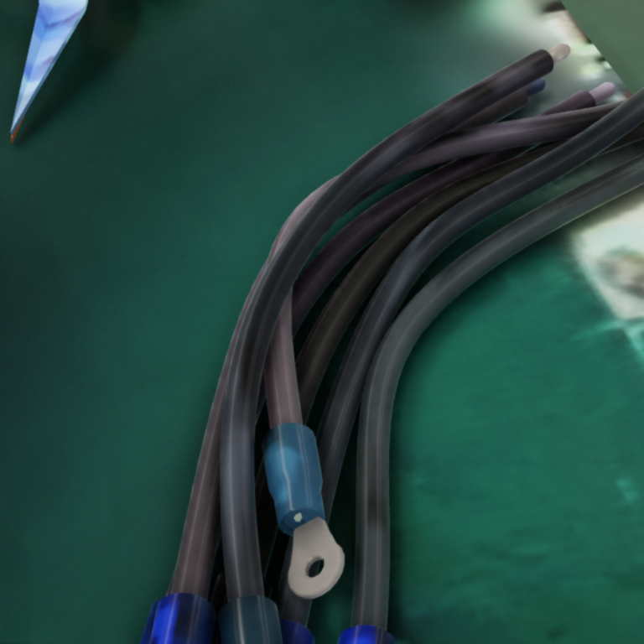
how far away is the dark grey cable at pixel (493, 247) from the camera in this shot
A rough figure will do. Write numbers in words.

forty-three centimetres

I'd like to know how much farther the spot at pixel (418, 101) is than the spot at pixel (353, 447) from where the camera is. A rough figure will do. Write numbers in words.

eleven centimetres

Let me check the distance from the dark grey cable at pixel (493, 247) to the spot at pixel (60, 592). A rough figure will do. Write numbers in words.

fifteen centimetres

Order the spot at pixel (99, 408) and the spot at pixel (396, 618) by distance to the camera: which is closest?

the spot at pixel (396, 618)

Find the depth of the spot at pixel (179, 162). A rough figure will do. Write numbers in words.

forty-eight centimetres

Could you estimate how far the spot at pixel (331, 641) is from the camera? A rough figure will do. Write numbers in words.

thirty-four centimetres

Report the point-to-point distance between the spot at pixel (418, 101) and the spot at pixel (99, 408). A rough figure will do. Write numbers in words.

fifteen centimetres

